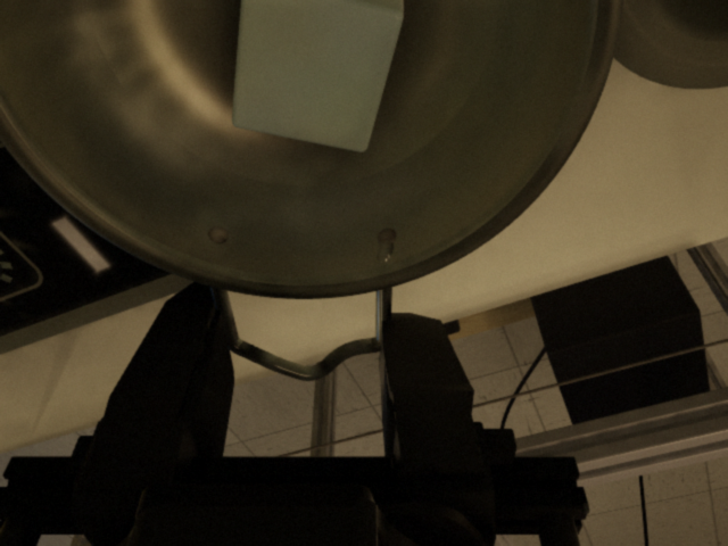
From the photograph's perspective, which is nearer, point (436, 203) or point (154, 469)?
point (154, 469)

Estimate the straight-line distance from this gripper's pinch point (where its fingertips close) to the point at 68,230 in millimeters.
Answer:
77

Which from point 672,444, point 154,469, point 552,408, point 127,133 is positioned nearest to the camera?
point 154,469

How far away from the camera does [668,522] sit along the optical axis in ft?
5.30

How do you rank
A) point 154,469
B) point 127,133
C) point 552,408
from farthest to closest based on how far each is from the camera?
point 552,408, point 127,133, point 154,469

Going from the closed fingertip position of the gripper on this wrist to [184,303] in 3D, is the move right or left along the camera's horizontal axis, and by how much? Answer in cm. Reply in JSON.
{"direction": "left", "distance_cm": 2.3}

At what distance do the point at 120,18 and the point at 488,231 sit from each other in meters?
0.08

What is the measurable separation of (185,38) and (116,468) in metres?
0.08

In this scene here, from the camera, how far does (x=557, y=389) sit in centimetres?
127.9

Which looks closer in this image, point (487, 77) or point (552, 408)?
point (487, 77)

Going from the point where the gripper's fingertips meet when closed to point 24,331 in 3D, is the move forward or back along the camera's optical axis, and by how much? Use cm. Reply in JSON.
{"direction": "forward", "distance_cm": 5.4}

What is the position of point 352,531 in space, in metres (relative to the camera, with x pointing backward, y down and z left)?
(-0.070, 0.028, 0.001)

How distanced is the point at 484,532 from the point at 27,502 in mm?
74

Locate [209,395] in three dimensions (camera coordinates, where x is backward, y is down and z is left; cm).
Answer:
(-12.0, 2.3, 2.9)

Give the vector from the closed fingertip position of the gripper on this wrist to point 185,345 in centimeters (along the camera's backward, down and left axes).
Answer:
(2.5, 0.2, 2.1)

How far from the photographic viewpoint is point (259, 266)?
0.418ft

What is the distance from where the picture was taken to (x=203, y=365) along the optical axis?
11.9cm

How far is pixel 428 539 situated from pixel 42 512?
0.06 metres

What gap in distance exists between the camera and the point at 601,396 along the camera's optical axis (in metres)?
0.74

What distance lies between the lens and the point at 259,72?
10.0cm

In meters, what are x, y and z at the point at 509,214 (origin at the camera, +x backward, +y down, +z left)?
(-0.114, -0.010, -0.026)

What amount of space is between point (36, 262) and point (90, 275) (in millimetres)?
15

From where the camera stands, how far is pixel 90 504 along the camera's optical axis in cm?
9.9

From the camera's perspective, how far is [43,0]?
0.344 ft

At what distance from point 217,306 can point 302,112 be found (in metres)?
0.05

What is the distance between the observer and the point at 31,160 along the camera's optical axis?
0.354 ft
